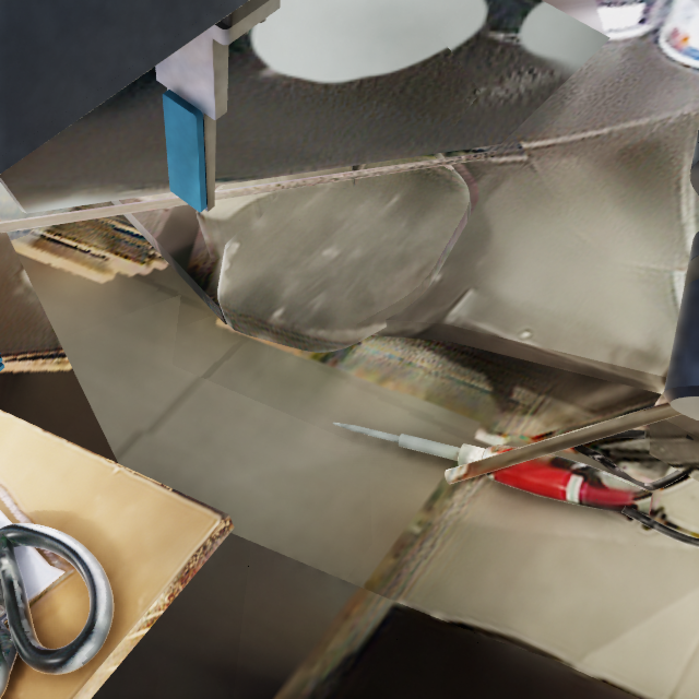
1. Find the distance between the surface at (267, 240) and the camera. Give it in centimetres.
The depth is 84.1 centimeters.
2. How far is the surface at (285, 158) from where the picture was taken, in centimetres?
It's about 71.5 centimeters away.
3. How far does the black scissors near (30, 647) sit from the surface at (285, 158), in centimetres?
36.5 centimeters or so.
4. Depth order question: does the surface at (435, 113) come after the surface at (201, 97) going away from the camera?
yes
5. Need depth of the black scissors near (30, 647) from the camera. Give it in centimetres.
43.4 centimeters, roughly.
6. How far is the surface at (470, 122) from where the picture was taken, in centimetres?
Roughly 86.1 centimeters.
